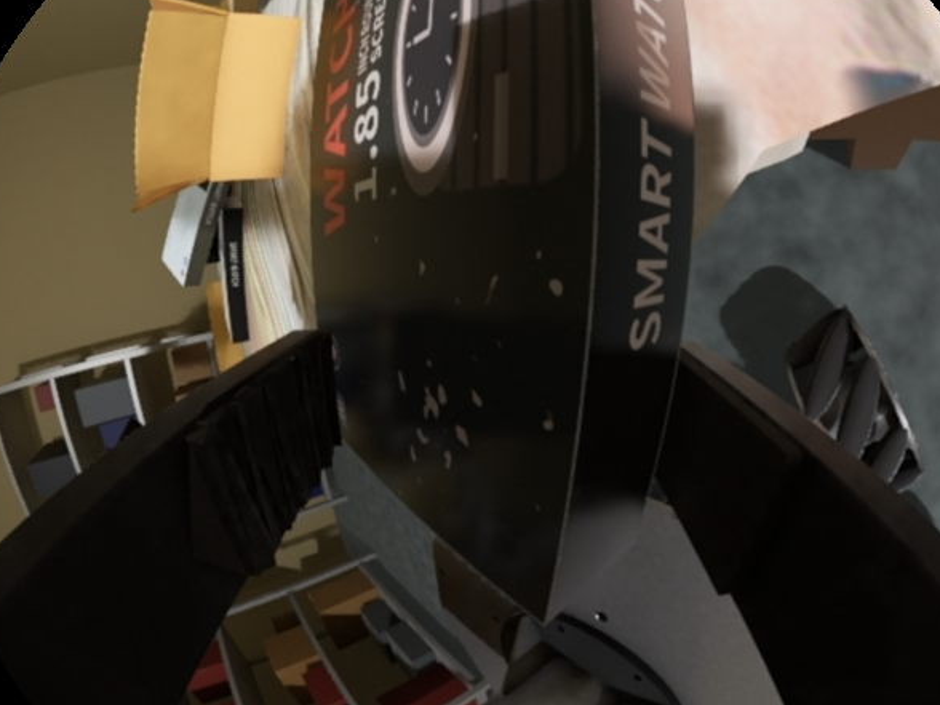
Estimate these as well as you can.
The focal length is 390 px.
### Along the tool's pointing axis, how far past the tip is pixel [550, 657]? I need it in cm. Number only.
11.8

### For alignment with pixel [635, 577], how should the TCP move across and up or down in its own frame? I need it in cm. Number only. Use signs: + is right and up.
(+10.3, -19.0)

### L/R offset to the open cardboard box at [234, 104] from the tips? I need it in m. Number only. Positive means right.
-0.169

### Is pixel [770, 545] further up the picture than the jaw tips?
No

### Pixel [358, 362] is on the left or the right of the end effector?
left

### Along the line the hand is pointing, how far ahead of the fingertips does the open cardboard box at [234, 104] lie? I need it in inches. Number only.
5.8

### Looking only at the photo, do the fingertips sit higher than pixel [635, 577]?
Yes

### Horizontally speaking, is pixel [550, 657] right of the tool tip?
Yes

